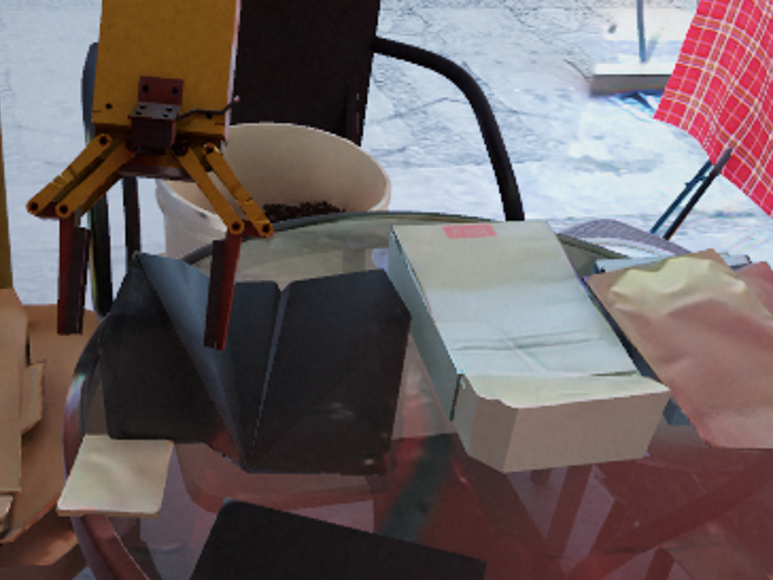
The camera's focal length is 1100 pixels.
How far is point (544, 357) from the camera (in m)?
0.78
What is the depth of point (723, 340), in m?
0.78
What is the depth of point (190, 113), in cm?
67.0
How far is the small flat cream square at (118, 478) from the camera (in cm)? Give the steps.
True size ≈ 6.1 cm
Endpoints: (70, 473), (165, 483)
Size in the image = √((165 - 70)² + (483 - 473)²) = 96 px
Depth = focal length · true size / size in the image = 1100 · 6.1 / 96 = 69.9 cm
